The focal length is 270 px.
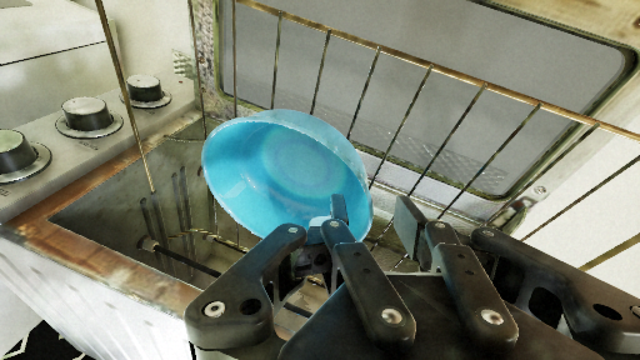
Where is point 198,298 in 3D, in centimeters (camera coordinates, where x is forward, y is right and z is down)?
(7.9, -3.5, 3.4)

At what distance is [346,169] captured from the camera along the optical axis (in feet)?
0.63

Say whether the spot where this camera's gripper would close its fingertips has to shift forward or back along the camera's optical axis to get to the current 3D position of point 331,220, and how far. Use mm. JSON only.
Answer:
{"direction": "back", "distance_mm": 45}

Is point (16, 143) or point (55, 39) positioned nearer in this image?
point (16, 143)

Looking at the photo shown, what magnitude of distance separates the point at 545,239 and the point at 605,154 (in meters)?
0.12

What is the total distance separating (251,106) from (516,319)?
0.861ft

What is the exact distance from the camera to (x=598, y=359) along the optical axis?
0.218 feet

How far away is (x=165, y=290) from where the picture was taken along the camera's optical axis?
0.522 feet

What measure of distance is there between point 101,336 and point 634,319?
350 mm

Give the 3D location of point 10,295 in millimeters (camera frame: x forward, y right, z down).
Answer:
(350, -395, 148)

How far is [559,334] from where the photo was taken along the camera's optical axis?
0.240 feet

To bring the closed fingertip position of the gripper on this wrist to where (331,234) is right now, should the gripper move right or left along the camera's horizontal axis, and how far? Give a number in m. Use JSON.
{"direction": "left", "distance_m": 0.025}

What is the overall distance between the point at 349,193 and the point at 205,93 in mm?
189

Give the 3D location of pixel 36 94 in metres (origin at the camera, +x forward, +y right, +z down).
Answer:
(0.284, -0.293, -0.089)

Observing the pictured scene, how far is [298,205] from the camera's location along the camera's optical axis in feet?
0.75

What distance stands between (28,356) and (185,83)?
525mm

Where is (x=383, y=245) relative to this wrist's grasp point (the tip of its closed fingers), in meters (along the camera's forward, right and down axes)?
(0.146, 0.043, 0.058)

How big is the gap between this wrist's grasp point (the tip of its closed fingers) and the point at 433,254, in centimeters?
6.6

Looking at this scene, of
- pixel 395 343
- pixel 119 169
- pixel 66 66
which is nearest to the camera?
pixel 395 343

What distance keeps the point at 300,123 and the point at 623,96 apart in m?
0.22

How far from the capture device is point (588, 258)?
343 millimetres

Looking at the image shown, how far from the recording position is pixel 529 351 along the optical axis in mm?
68

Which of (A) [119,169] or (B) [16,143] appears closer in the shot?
(B) [16,143]

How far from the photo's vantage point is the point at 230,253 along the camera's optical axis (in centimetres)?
45.8

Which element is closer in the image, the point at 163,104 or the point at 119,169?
the point at 119,169

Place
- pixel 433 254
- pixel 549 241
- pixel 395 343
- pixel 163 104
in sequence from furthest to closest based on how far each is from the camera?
1. pixel 549 241
2. pixel 163 104
3. pixel 433 254
4. pixel 395 343

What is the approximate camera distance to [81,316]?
224 millimetres
